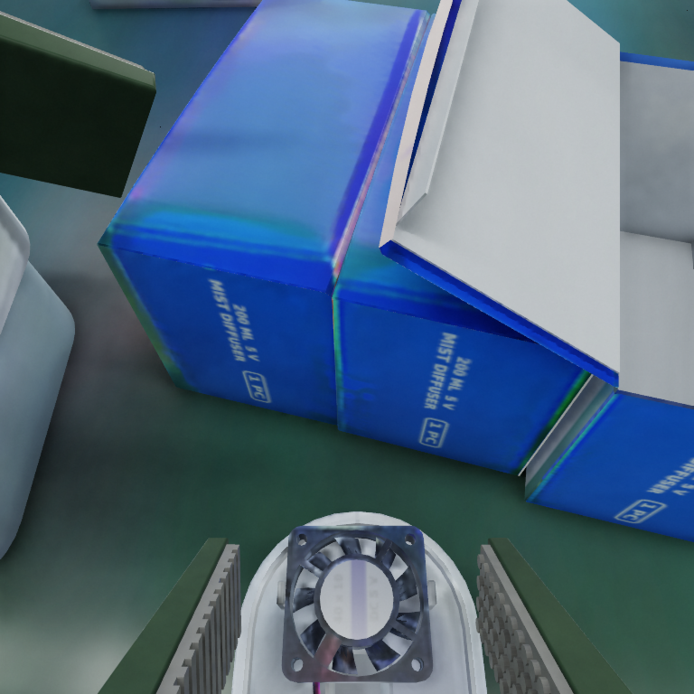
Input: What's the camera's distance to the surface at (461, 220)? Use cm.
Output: 14.6 centimetres
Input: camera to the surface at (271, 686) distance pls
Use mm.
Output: 147 millimetres
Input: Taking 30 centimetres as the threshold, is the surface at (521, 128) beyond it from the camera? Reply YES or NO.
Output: NO
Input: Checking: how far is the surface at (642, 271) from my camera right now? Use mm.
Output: 306 millimetres
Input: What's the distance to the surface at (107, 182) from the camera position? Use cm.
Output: 9.8 centimetres
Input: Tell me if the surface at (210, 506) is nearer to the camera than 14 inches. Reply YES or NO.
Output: YES
